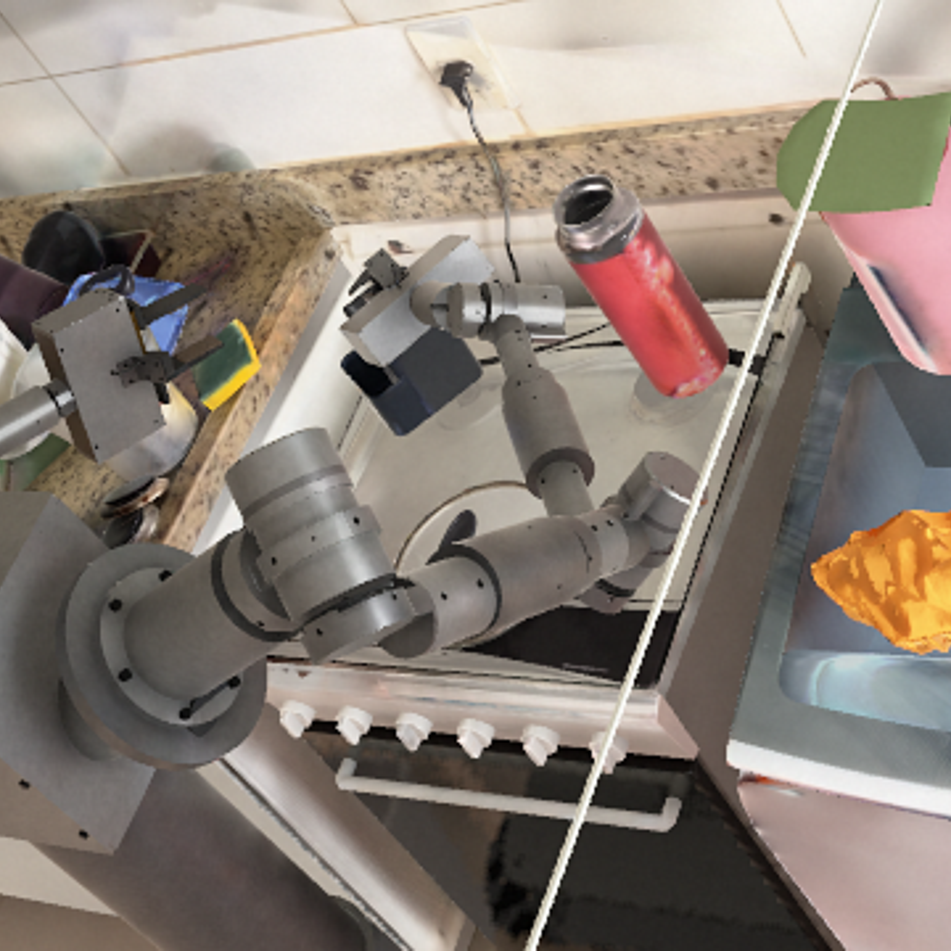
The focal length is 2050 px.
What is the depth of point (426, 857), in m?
2.426
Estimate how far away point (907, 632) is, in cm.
163.0
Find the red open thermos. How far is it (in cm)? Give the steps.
Location: (598, 249)
Endpoints: (600, 308), (676, 262)
Span in the image = √((676 − 600)² + (308 − 262)²) = 89 px
Actual span ≈ 8.6 cm
Depth = focal length × actual span / span in the image = 2050 × 8.6 / 89 = 198.1 cm
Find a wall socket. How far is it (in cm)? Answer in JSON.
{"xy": [492, 93], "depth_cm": 217.4}
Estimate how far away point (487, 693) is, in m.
2.018
